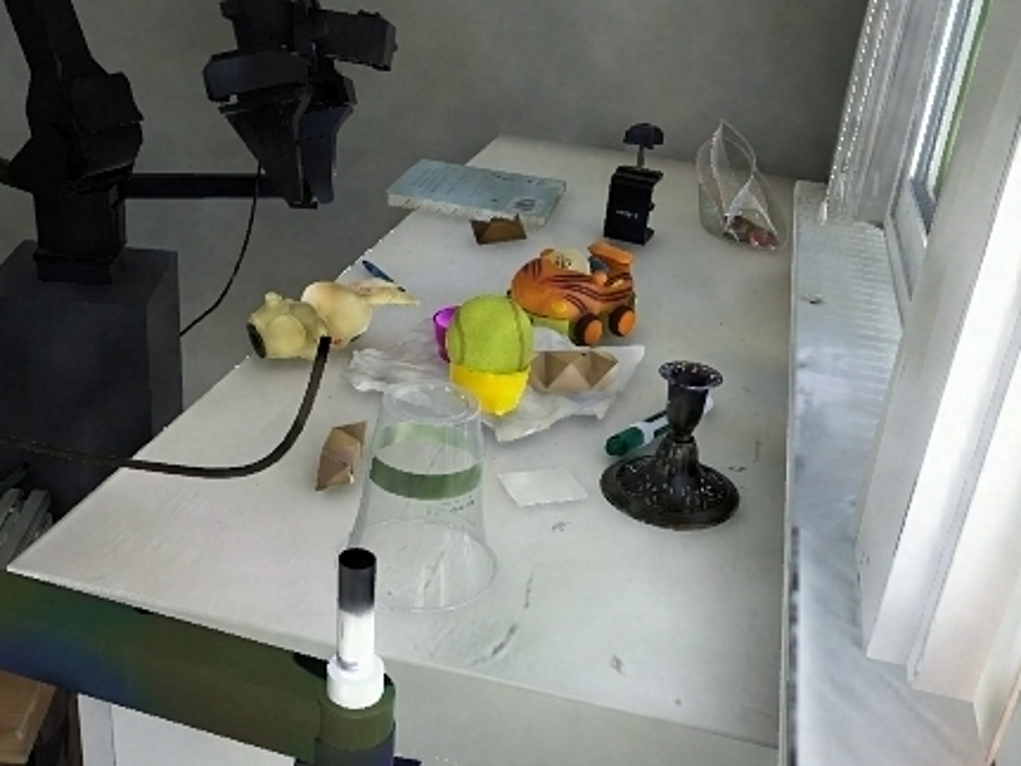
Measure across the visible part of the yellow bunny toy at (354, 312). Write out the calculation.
Physical span ≈ 13.6 cm
Edges: (248, 334), (418, 300)
Span in pixels = √((418 − 248)² + (334 − 300)²) = 173 px
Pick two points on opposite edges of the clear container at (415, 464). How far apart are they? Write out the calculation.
Physical span ≈ 13.0 cm
Edges: (415, 379), (415, 614)
Span in pixels = 614 − 379 = 235 px
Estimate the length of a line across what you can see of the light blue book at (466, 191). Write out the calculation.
Physical span ≈ 18.7 cm
Edges: (396, 180), (556, 205)
Span in pixels = √((556 − 396)² + (205 − 180)²) = 162 px
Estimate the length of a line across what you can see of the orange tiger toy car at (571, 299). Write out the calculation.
Physical span ≈ 7.9 cm
Edges: (569, 249), (574, 338)
Span in pixels = √((574 − 569)² + (338 − 249)²) = 89 px
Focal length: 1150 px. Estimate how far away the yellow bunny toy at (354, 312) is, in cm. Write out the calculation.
Depth = focal length × physical span / span in pixels = 1150 × 13.6 / 173 = 90.4 cm
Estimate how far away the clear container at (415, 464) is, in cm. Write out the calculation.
Depth = focal length × physical span / span in pixels = 1150 × 13.0 / 235 = 63.6 cm
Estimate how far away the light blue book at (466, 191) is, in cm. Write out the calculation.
Depth = focal length × physical span / span in pixels = 1150 × 18.7 / 162 = 132.7 cm
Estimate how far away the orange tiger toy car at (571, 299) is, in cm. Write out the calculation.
Depth = focal length × physical span / span in pixels = 1150 × 7.9 / 89 = 102.1 cm
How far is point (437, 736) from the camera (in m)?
0.620
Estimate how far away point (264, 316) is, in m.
0.882
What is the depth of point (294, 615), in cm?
62.4
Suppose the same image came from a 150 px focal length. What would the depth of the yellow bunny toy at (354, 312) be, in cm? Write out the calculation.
Depth = focal length × physical span / span in pixels = 150 × 13.6 / 173 = 11.8 cm
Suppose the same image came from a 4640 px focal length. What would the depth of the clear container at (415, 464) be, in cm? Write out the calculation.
Depth = focal length × physical span / span in pixels = 4640 × 13.0 / 235 = 256.7 cm
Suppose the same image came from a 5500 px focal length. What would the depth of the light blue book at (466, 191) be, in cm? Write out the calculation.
Depth = focal length × physical span / span in pixels = 5500 × 18.7 / 162 = 634.9 cm
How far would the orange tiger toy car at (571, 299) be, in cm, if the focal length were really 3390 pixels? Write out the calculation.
Depth = focal length × physical span / span in pixels = 3390 × 7.9 / 89 = 300.9 cm
